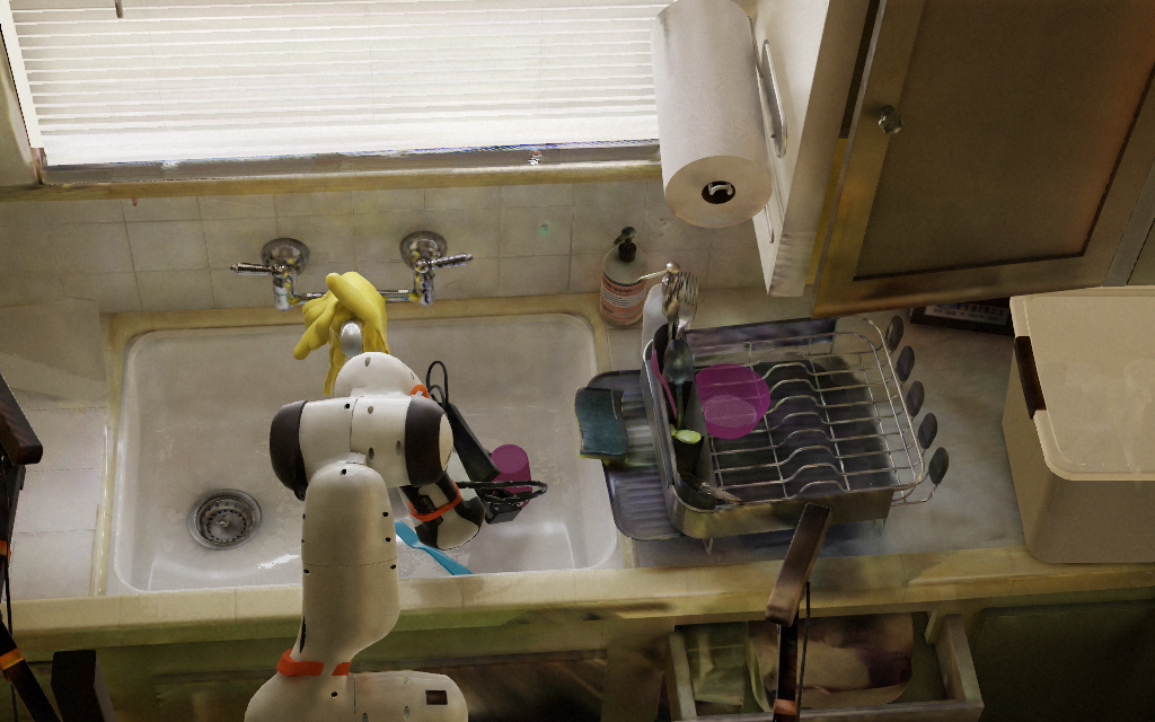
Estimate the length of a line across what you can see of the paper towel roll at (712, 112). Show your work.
Actual size ≈ 13.0 cm
Edges: (657, 118), (761, 107)
Size in pixels = √((761 − 657)² + (118 − 107)²) = 105 px
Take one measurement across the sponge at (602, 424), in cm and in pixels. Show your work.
Actual size ≈ 6.6 cm
Edges: (578, 424), (624, 424)
Size in pixels = 624 − 578 = 46 px
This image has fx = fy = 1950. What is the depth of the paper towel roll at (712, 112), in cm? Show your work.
Distance = focal length × actual size ÷ size in pixels = 1950 × 13.0 ÷ 105 = 241.4 cm
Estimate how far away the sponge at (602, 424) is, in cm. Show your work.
Distance = focal length × actual size ÷ size in pixels = 1950 × 6.6 ÷ 46 = 279.8 cm
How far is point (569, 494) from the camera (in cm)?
301.9
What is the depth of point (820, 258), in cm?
251.8
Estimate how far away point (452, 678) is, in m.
2.815
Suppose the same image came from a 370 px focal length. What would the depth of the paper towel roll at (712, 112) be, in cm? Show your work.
Distance = focal length × actual size ÷ size in pixels = 370 × 13.0 ÷ 105 = 45.8 cm
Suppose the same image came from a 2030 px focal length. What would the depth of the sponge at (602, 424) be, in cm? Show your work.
Distance = focal length × actual size ÷ size in pixels = 2030 × 6.6 ÷ 46 = 291.3 cm
